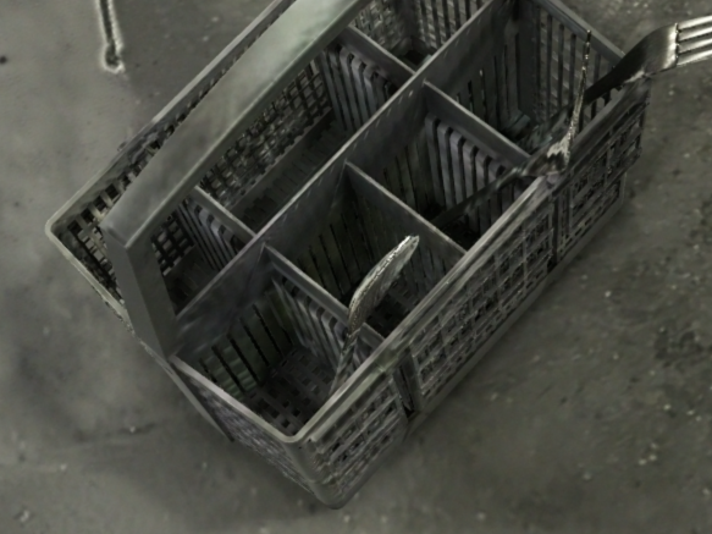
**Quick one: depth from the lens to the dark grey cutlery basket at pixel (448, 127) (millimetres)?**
733mm

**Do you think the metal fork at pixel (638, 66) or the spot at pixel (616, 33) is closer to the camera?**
the metal fork at pixel (638, 66)

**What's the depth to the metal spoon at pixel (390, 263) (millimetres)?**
646mm

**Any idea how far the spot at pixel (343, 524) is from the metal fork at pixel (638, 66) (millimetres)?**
245mm

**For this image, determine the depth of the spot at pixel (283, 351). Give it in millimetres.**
781mm

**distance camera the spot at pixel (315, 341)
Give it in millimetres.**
757mm

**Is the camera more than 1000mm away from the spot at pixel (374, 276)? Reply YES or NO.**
NO

